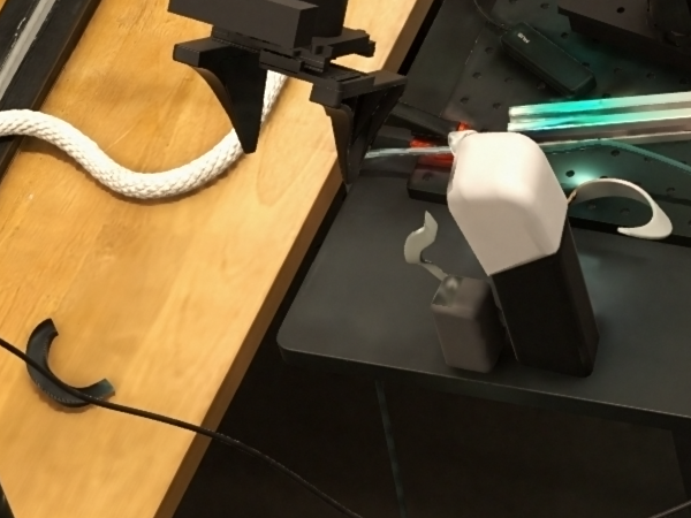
* **depth reading for the white braided rope at (199, 176) (metres):** 3.24
* **depth reading for the white rounded box at (509, 184) (metres):** 2.91
* **depth reading for the black rectangular box at (585, 81) (metres):** 3.20
* **depth reading for the small grey block at (462, 307) (metres):** 3.02
